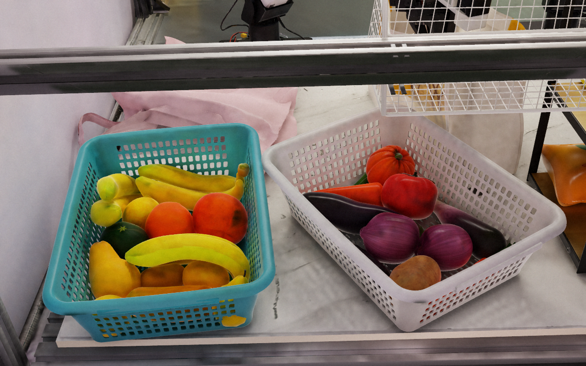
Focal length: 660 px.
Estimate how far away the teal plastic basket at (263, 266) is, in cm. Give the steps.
Real size ≈ 26.2 cm
Opposite edges: (54, 243), (270, 220)
Size in the image = √((270 - 54)² + (243 - 220)²) = 217 px
Distance = focal length · real size / size in the image = 660 · 26.2 / 217 = 79.7 cm
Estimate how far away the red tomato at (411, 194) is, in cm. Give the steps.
Real size ≈ 7.6 cm
Opposite edges: (384, 182), (434, 205)
Size in the image = √((434 - 384)² + (205 - 182)²) = 55 px
Distance = focal length · real size / size in the image = 660 · 7.6 / 55 = 91.2 cm
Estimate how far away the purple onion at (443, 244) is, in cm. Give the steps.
Real size ≈ 6.7 cm
Opposite edges: (423, 232), (468, 260)
Size in the image = √((468 - 423)² + (260 - 232)²) = 53 px
Distance = focal length · real size / size in the image = 660 · 6.7 / 53 = 83.4 cm
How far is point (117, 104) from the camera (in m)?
1.354
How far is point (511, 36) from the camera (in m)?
0.553
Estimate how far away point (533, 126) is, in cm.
114.8
